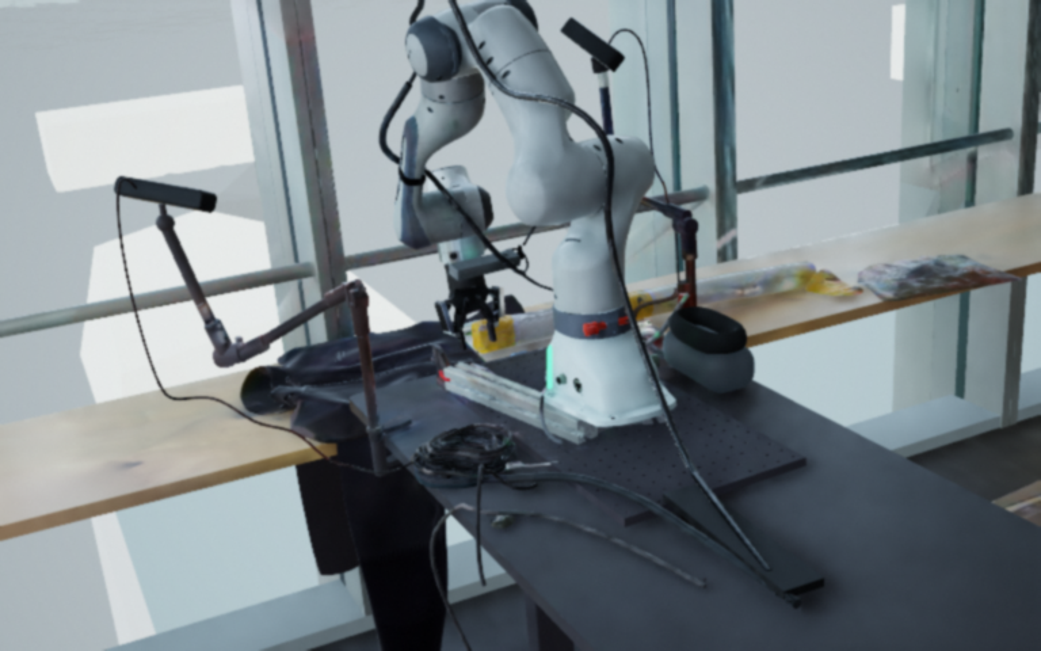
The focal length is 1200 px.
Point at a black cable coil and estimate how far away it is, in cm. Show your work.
Location: (429, 467)
Edge pixels: (414, 472), (513, 442)
Span in the image = √((513 - 414)² + (472 - 442)²) = 103 px
True span ≈ 15.8 cm
Depth = focal length · true span / span in the image = 1200 · 15.8 / 103 = 184.1 cm
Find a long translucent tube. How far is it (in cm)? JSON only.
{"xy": [796, 271], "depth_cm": 273.1}
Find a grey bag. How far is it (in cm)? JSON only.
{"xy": [902, 275], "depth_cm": 273.3}
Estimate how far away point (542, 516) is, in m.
1.62
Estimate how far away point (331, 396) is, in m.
2.27
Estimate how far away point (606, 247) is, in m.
1.78
